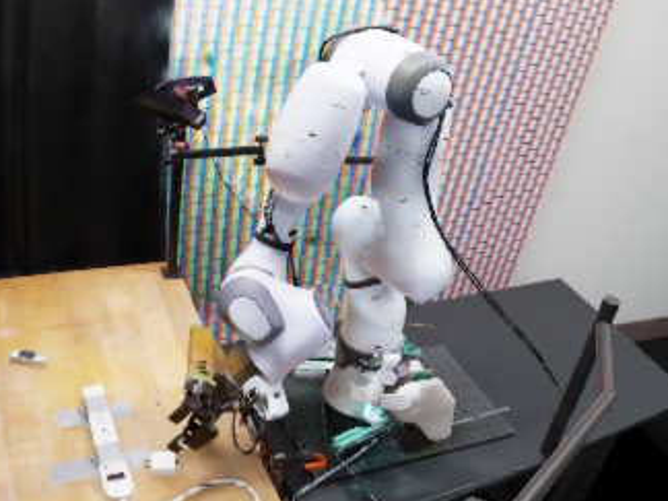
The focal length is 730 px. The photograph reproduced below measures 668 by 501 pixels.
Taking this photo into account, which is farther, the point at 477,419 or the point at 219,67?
the point at 219,67

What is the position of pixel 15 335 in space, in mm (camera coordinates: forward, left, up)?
(1482, 700, -161)

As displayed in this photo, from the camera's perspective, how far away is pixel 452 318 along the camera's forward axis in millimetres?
1768

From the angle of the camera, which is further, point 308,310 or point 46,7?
point 46,7

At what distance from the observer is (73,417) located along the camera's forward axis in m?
1.295

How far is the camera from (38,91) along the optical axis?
1.497 metres

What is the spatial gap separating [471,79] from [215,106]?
0.747 metres

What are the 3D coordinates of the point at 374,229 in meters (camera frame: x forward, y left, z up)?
(1.208, -0.066, 0.034)

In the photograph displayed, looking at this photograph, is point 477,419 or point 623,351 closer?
point 477,419

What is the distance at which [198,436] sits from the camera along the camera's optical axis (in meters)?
1.100

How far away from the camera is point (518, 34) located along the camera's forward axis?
201.9cm

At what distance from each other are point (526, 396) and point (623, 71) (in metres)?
1.389

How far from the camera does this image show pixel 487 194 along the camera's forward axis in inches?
92.09

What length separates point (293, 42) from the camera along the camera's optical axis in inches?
69.84

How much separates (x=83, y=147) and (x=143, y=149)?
0.144 metres

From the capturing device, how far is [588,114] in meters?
2.393

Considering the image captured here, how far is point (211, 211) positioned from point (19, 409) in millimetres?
816
